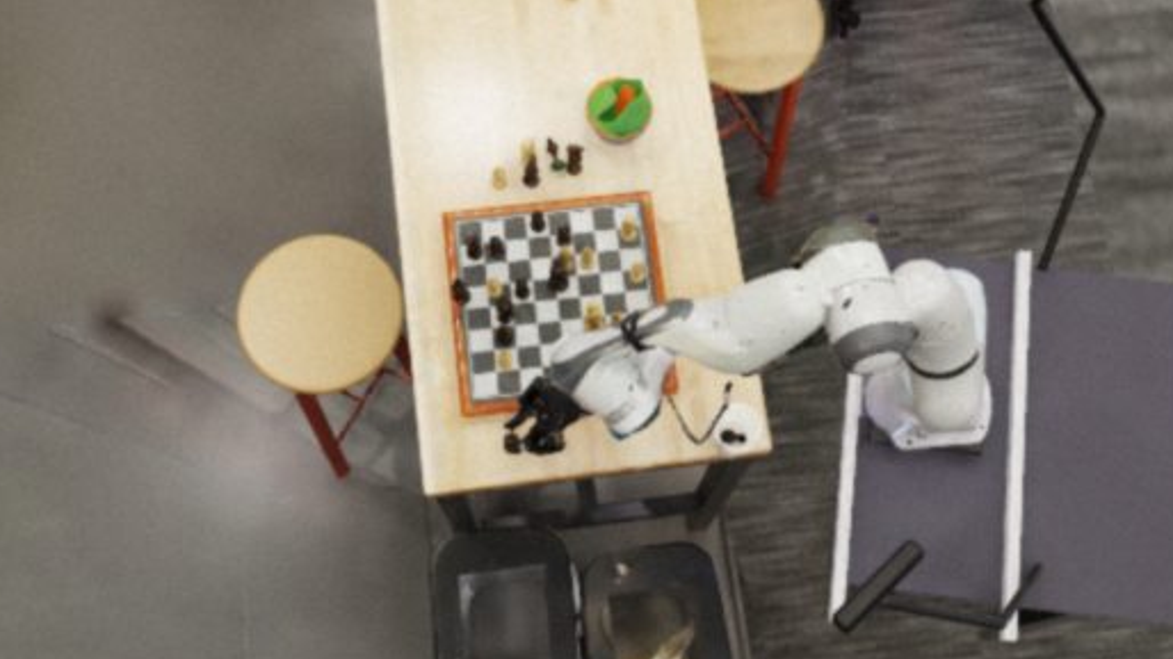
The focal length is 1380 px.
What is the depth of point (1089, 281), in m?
2.602
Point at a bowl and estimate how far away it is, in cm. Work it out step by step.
Pixel: (601, 108)
Edge pixels: (588, 108), (650, 108)
Apparent span = 650 - 588 = 62 px
Real span ≈ 11.0 cm
Depth = focal length × real span / apparent span = 1380 × 11.0 / 62 = 244.8 cm
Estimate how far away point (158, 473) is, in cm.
333.4
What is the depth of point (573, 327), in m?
2.404
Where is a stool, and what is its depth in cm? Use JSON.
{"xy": [749, 30], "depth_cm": 294.8}
